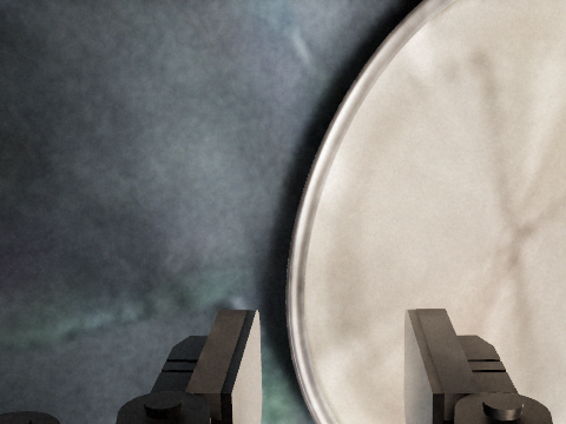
**Question:** Is the point at (x=435, y=42) less than 40 centimeters away from where the picture was taken? Reply YES or NO.
**Answer:** YES

**Question:** Is the point at (x=204, y=95) at a shallower depth than the point at (x=445, y=403)? Reply YES or NO.
**Answer:** NO

**Question:** Is it the case that the point at (x=334, y=404) is closer to the camera than the point at (x=14, y=249)? Reply YES or NO.
**Answer:** NO

**Question:** What's the spatial distance between the point at (x=14, y=249) and the point at (x=204, y=95), in centimetres? Reply in plain English.
**Answer:** ~4.7 centimeters

